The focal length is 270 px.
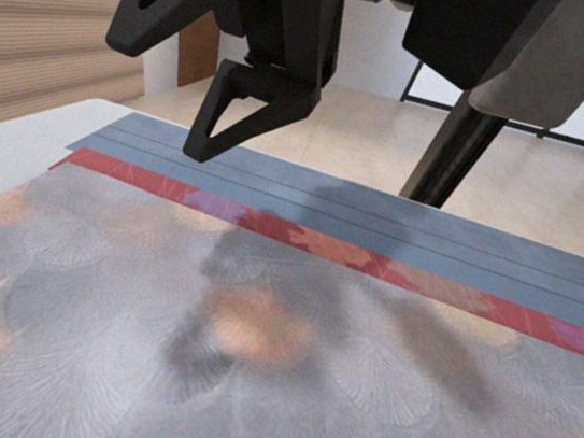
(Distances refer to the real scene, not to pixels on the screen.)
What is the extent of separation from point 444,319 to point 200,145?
19.0cm

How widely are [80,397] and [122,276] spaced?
0.060m

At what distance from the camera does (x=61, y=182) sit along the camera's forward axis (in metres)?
0.183

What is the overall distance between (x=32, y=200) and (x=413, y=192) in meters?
0.963

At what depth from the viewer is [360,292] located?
19.7 centimetres

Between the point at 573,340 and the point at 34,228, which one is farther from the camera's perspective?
the point at 573,340

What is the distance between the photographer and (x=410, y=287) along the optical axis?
21.9 cm

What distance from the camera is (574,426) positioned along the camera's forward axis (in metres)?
0.175

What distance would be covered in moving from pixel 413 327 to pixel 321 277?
0.061 meters

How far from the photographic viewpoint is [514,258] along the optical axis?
0.291m

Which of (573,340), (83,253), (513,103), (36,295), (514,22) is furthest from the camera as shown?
(513,103)

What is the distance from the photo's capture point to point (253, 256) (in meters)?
0.190

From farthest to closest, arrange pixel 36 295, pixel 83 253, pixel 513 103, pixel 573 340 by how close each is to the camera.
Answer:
pixel 513 103 > pixel 573 340 > pixel 83 253 > pixel 36 295

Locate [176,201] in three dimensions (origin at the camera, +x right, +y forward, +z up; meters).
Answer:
(-0.099, 0.211, 0.016)

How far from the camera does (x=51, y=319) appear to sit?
11.8 cm

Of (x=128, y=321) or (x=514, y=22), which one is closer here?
(x=514, y=22)

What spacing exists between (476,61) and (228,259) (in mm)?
160

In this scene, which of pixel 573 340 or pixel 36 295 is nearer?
pixel 36 295

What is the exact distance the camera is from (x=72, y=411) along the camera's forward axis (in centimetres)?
10.0

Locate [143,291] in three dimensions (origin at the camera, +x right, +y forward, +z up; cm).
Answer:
(-8.7, 14.5, -4.0)

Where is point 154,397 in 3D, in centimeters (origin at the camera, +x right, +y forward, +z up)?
(-6.1, 11.4, -7.6)

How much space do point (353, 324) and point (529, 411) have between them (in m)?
0.091

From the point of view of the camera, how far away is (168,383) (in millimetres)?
119
